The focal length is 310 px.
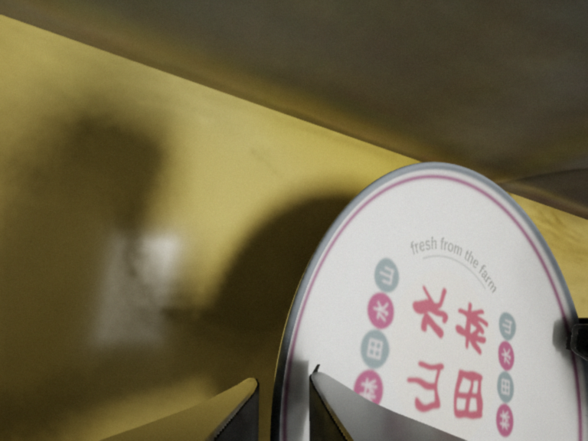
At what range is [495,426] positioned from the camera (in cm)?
14.0

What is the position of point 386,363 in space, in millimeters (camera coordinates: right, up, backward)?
(35, -54, -117)

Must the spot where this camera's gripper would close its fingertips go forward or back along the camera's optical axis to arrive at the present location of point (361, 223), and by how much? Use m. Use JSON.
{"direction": "forward", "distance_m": 0.026}

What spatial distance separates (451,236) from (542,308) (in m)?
0.07

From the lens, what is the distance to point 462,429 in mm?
129

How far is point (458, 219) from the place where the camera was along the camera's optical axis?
0.483 feet

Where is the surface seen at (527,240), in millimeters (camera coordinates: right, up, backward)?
(121, -11, -160)

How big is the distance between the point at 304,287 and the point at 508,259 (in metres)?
0.13

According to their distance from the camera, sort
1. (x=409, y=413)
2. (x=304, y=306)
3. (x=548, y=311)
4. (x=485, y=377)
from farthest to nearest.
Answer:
(x=548, y=311) → (x=485, y=377) → (x=409, y=413) → (x=304, y=306)

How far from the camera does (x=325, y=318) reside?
0.333ft

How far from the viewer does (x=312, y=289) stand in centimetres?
9.4

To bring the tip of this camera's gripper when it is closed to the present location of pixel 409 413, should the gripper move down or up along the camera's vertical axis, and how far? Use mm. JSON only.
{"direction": "down", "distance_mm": 24}

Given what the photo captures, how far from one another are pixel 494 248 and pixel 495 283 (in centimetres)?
1.8

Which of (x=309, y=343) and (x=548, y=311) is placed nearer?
(x=309, y=343)

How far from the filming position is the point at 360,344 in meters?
0.11

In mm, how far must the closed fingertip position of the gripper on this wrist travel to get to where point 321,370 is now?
18

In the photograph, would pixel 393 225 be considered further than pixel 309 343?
Yes

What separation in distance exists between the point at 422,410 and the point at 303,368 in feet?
0.21

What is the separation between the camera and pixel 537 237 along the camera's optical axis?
160 mm

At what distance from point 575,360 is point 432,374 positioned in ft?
0.31

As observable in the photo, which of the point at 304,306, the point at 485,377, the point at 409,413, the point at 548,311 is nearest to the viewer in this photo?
the point at 304,306

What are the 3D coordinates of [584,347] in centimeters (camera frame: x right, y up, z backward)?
(14.4, -6.3, -15.3)

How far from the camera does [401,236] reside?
13.0 cm

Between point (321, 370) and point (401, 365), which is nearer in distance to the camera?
point (321, 370)

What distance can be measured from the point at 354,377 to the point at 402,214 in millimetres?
65

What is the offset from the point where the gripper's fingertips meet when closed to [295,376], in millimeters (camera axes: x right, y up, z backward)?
(3, 5, -2)

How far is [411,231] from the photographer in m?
0.13
